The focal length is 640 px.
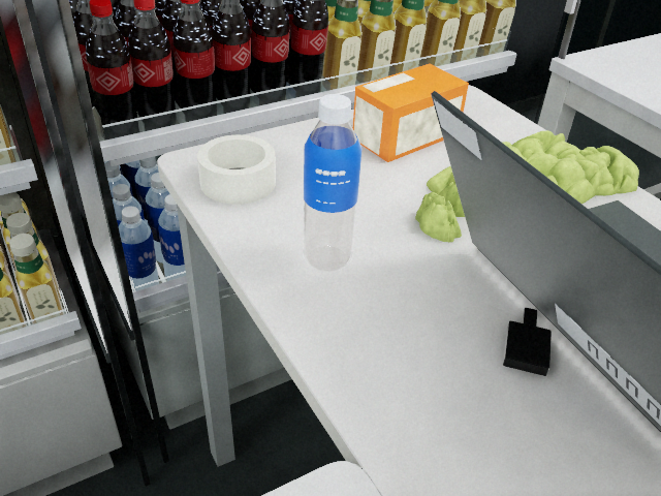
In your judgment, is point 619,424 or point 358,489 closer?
point 358,489

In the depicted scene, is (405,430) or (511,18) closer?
(405,430)

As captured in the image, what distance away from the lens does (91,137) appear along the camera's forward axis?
88.1 centimetres

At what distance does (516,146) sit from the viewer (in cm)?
94.1

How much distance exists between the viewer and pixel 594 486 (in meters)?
0.554

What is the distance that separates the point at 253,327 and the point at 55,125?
2.159ft

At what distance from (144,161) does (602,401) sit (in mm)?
894

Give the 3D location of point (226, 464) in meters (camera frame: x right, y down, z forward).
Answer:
(-0.225, 0.469, 1.390)

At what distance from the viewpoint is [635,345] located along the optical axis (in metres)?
0.524

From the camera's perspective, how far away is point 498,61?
1.325 metres

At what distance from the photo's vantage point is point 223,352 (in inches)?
46.40

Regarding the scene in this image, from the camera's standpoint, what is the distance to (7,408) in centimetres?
110.5

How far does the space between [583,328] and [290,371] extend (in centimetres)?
29.0

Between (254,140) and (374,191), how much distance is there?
18.2 centimetres

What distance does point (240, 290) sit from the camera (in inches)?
29.08

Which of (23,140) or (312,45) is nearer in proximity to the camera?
(312,45)

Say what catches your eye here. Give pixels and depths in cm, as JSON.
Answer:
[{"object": "white tape roll", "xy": [229, 190], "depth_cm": 84.0}, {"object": "black laptop", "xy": [517, 230], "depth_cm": 61.8}, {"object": "clear water bottle", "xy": [327, 222], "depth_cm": 70.2}]

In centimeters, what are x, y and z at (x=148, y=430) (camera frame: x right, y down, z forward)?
(-41.2, 41.2, 144.8)
